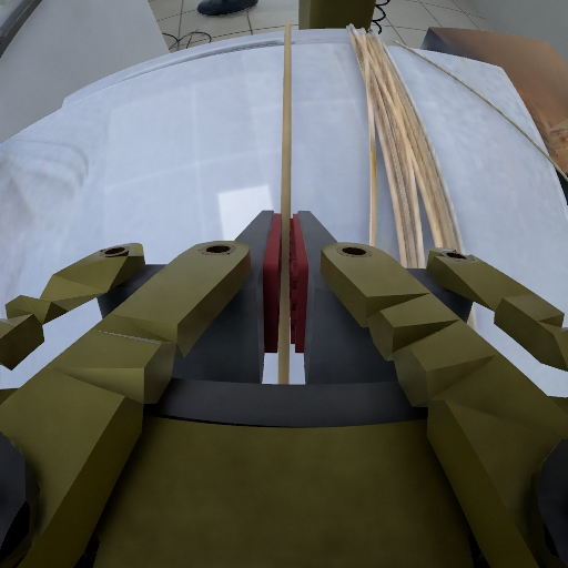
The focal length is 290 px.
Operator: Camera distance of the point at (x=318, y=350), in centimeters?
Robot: 4.8 cm.
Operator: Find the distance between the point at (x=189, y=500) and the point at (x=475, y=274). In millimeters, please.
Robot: 48 mm.
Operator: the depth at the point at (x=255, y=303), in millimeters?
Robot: 45 mm.
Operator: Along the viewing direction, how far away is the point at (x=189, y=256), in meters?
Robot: 0.043 m.
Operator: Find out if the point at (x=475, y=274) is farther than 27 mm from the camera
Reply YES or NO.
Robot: YES.
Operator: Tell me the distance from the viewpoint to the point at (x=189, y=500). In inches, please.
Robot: 0.6 in.
